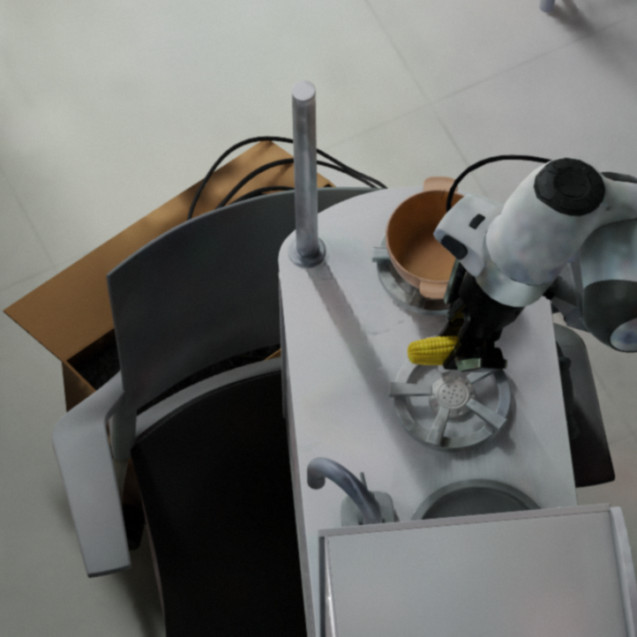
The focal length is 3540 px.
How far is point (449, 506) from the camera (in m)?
3.912
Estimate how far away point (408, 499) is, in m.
3.892
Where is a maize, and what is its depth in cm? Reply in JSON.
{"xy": [438, 351], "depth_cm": 382.1}
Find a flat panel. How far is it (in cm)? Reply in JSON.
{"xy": [624, 554], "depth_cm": 341.4}
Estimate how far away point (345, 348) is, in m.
3.975
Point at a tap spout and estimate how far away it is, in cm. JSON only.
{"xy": [334, 473], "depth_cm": 372.7}
